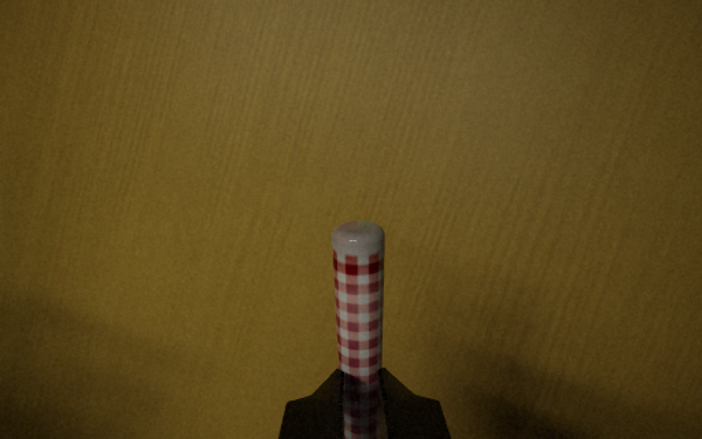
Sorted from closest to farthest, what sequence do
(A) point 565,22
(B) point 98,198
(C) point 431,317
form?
(A) point 565,22, (C) point 431,317, (B) point 98,198

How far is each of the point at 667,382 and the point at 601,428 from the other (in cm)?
3.9

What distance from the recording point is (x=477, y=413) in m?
0.290

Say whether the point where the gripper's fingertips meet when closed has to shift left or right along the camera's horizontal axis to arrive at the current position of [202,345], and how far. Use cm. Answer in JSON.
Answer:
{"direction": "left", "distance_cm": 8.7}

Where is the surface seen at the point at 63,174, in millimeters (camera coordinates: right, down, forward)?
(-167, -26, 328)

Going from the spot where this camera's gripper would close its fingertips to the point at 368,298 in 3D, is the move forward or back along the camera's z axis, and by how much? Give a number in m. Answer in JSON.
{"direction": "back", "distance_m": 0.019}

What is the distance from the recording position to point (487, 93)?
0.898 feet

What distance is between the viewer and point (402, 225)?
0.947 ft

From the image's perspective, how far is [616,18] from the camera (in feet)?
0.848

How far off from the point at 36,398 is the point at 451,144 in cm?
29.3

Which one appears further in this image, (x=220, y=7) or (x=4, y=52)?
(x=4, y=52)

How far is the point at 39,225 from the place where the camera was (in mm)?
335

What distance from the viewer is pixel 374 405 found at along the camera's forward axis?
6.36 inches

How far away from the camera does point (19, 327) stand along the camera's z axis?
1.130 feet

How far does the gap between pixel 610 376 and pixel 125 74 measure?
11.79 inches

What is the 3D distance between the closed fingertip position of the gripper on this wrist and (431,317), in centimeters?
12.9

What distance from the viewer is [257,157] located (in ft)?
0.990

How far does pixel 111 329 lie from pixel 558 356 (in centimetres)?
24.9

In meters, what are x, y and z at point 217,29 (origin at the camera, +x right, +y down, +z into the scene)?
(-0.071, -0.101, 0.300)

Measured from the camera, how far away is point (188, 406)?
32.5cm

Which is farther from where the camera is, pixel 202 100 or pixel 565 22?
pixel 202 100

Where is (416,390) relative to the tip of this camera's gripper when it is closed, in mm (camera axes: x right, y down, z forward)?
(31, 44, 128)

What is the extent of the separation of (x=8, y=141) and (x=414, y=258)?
0.815ft

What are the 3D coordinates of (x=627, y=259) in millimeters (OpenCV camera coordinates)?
(131, 19, 267)

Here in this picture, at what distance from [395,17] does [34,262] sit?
253 mm

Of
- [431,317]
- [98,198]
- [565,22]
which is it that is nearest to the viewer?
[565,22]
